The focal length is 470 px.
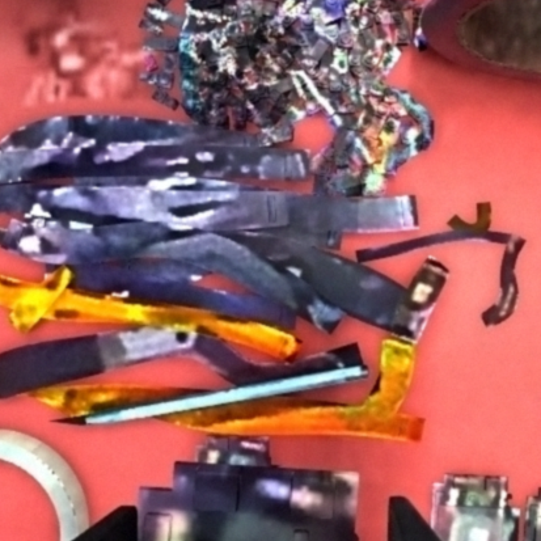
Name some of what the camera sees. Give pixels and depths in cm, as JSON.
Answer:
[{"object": "dark strip", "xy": [49, 169], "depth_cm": 25.7}, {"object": "orange strip", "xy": [279, 417], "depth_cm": 26.0}]

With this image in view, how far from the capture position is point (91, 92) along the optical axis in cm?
25.4

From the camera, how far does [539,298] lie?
0.236m

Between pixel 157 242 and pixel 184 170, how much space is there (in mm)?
40

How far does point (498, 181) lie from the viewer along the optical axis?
23.1 cm

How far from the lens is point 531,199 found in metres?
0.230

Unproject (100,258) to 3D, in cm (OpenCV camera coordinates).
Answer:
(-8.6, -0.8, 25.6)

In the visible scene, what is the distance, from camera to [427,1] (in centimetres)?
16.6

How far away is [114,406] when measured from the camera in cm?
27.2

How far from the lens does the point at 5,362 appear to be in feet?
0.901

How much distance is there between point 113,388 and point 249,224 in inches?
4.52

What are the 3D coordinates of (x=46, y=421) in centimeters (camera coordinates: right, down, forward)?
(-11.8, 7.9, 28.1)

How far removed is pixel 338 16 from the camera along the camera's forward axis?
0.224m

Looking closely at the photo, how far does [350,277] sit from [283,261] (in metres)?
0.036

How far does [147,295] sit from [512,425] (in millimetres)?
207
